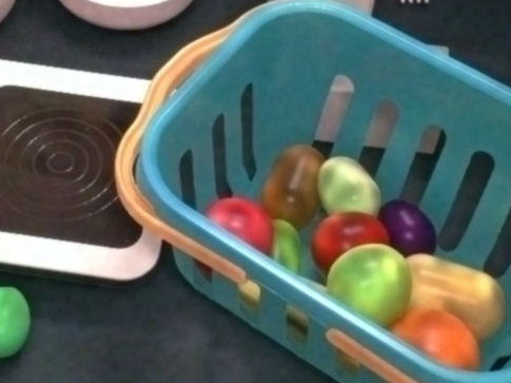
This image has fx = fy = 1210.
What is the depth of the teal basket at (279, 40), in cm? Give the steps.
Real size ≈ 19.3 cm
Edge pixels: (300, 357), (453, 59)
Size in the image = √((453 - 300)² + (357 - 59)²) = 335 px
Depth = focal length × real size / size in the image = 1210 × 19.3 / 335 = 69.7 cm
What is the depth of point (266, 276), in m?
0.590
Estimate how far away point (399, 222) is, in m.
0.720
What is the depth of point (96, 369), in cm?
69.6
